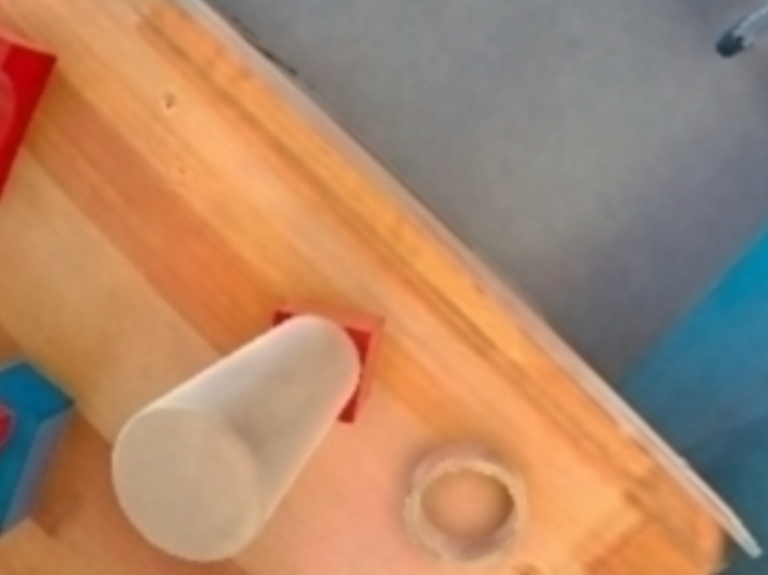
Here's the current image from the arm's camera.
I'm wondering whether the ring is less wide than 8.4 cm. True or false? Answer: True
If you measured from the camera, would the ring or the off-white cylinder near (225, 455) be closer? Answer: The off-white cylinder
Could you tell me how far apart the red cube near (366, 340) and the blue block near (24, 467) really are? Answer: 14.0 cm
